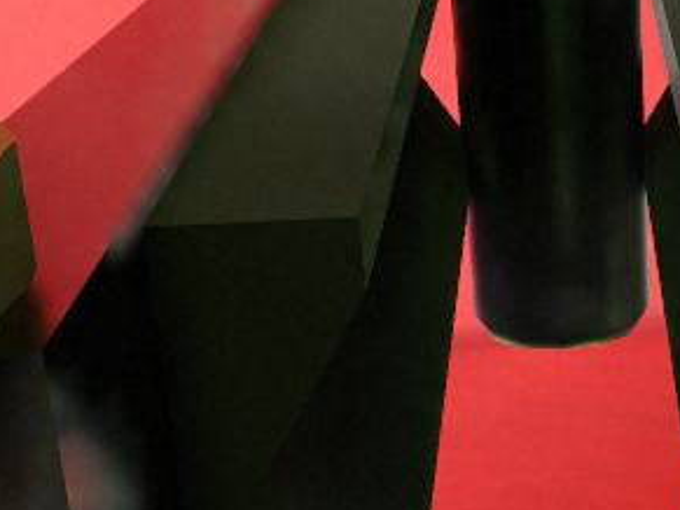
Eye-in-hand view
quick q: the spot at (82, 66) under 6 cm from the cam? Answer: No
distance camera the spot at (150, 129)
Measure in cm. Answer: 7.4 cm
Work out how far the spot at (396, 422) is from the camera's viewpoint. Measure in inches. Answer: 3.3 in
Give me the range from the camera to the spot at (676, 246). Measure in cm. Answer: 10.5 cm
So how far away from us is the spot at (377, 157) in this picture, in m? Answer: 0.072 m
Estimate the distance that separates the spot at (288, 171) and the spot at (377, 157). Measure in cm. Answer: 0.4 cm
